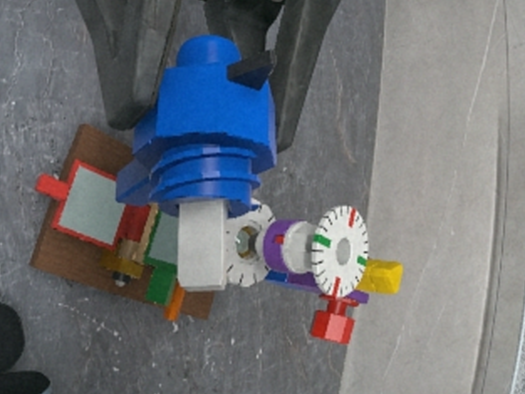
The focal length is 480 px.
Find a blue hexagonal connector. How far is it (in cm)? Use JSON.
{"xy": [212, 91], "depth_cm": 9.4}
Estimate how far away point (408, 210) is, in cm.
75.3
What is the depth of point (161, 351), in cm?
47.3
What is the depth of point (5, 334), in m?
0.351
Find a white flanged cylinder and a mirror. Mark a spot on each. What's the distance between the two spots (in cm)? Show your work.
White flanged cylinder: pixel (326, 255), depth ~ 27.3 cm
Mirror: pixel (81, 198), depth ~ 37.9 cm
Difference across the image ~ 18.6 cm
Depth difference = 37.9 - 27.3 = 10.6 cm
Total distance = sqrt(difference across the image**2 + depth difference**2) = sqrt(18.6**2 + 10.6**2) = 21.4 cm
